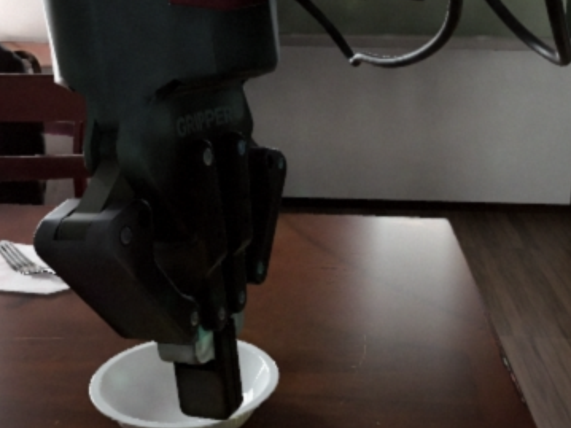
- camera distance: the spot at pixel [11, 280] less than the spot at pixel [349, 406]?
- no
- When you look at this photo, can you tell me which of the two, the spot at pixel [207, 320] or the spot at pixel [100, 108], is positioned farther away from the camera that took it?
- the spot at pixel [207, 320]
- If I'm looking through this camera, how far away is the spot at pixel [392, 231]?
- approximately 992 mm
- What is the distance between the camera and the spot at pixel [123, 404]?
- approximately 547 mm
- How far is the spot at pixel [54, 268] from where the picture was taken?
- approximately 215 mm
